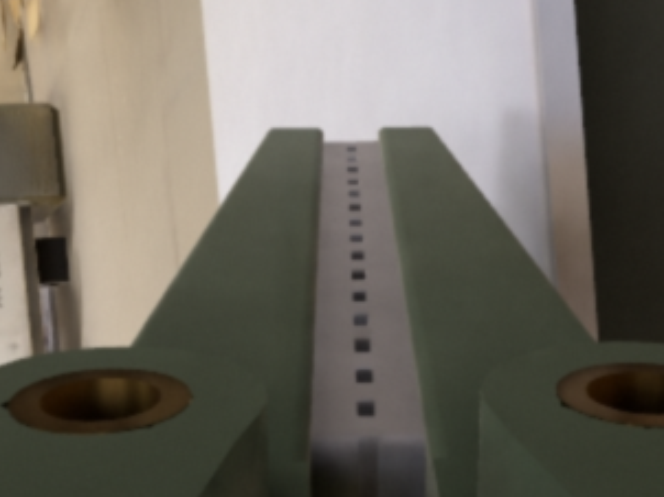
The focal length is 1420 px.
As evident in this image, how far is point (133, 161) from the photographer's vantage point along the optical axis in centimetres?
40.0

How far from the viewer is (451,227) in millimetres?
88

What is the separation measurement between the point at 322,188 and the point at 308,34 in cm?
9.2

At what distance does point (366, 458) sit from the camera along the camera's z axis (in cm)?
5.8

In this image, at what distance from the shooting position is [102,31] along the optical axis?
1.452ft

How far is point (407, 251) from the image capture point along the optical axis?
8.3 centimetres

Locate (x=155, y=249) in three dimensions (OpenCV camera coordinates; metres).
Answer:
(-0.046, 0.000, 0.373)

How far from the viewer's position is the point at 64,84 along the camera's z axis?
576mm

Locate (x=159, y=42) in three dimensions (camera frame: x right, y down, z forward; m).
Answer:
(-0.040, -0.048, 0.338)

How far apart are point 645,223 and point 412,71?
0.031 meters

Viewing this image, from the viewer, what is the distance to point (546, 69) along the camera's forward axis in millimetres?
121

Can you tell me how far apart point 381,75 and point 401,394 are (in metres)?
0.104

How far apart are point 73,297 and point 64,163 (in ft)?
0.196

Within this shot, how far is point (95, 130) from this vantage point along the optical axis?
0.484m

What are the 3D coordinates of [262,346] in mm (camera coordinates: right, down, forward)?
(-3, 5, 66)

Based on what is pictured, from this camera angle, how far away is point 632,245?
156 millimetres

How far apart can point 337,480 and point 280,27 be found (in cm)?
15.5

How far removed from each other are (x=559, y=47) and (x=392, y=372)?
0.205 ft
